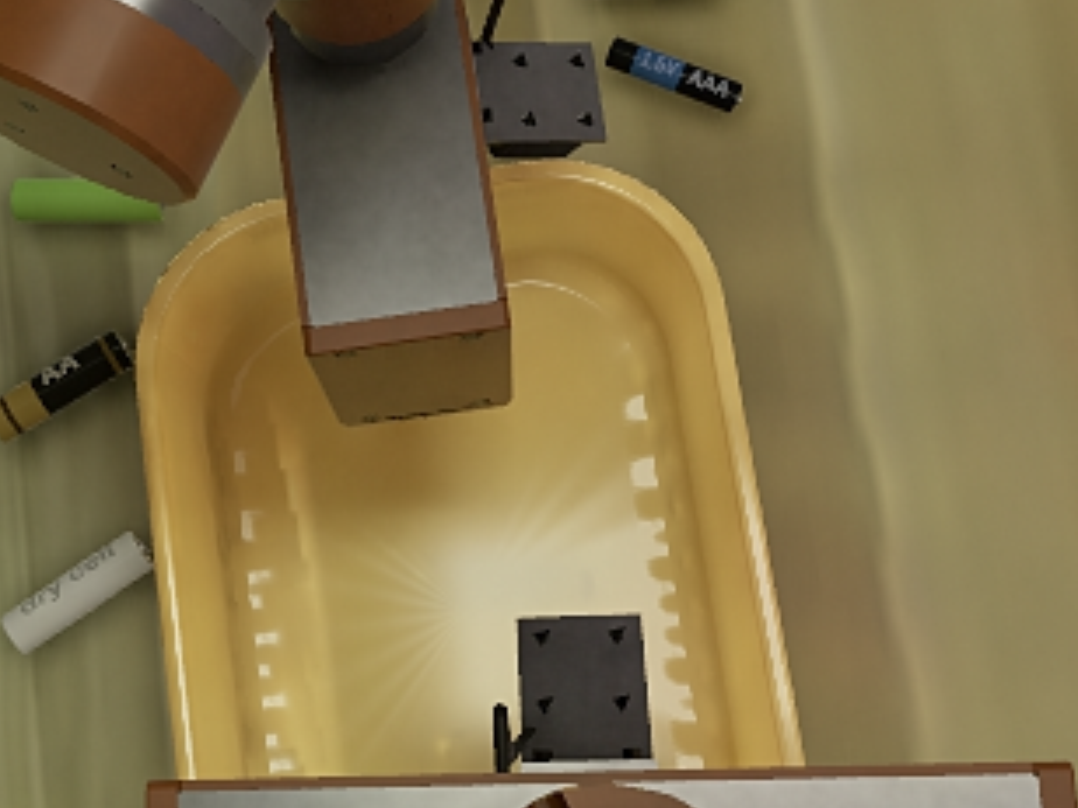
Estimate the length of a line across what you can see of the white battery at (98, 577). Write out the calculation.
Real size ≈ 5.1 cm
Edges: (11, 636), (146, 546)
Size in pixels = √((146 − 11)² + (636 − 546)²) = 162 px
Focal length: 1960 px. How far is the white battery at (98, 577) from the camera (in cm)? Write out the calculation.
Distance from the camera = focal length × real size ÷ size in pixels = 1960 × 5.1 ÷ 162 = 61.7 cm
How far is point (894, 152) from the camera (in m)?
0.622
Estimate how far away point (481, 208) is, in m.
0.413
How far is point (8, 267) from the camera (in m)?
0.655
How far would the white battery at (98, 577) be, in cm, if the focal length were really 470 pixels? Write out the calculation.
Distance from the camera = focal length × real size ÷ size in pixels = 470 × 5.1 ÷ 162 = 14.8 cm
